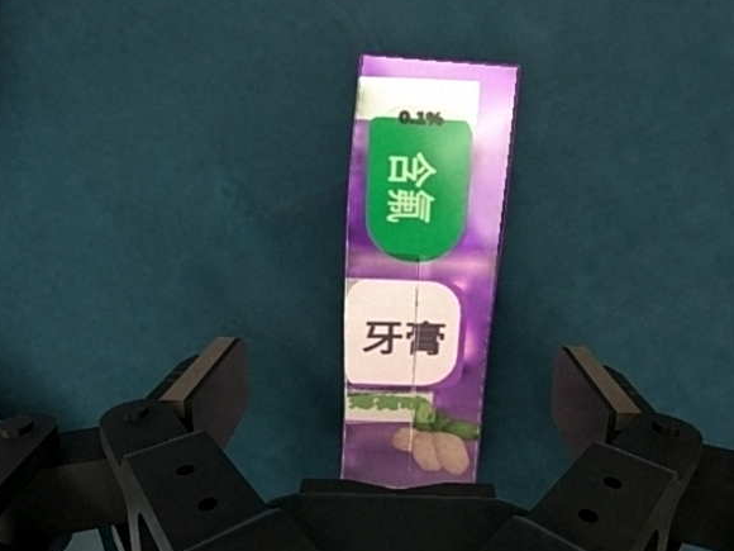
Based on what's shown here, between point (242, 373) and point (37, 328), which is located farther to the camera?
point (37, 328)

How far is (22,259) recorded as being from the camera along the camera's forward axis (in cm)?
24.0

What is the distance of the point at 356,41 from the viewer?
205 mm

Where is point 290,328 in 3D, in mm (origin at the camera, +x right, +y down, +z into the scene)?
(-34, 24, 239)

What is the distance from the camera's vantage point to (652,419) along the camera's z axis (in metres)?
0.099

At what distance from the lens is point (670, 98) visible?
0.200m

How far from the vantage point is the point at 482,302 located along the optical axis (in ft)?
0.610

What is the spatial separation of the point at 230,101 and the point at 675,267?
201 millimetres

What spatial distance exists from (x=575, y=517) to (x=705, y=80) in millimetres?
202

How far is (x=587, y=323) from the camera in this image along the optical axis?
22.8 centimetres

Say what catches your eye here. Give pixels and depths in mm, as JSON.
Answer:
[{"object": "purple toothpaste box", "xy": [395, 236], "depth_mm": 180}]

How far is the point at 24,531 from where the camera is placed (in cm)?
9.7

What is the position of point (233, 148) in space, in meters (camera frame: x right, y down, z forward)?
(-0.055, -0.053, 0.220)

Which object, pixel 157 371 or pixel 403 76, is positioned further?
pixel 157 371

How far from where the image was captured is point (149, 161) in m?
0.224

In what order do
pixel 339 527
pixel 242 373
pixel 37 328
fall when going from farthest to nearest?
pixel 37 328, pixel 242 373, pixel 339 527

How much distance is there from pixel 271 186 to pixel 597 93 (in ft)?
0.459
